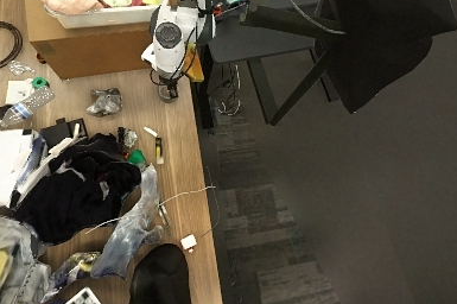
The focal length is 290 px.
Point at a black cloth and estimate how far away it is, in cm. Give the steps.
Location: (87, 202)
Edge pixels: (48, 166), (118, 221)
Apparent size = sqrt((118 - 48)**2 + (221 - 166)**2) = 89 px
Real size ~ 29.5 cm
Distance = focal length * real size / apparent size = 290 * 29.5 / 89 = 96.1 cm
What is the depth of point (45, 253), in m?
0.967
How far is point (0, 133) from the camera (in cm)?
101.7
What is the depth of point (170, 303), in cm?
92.0
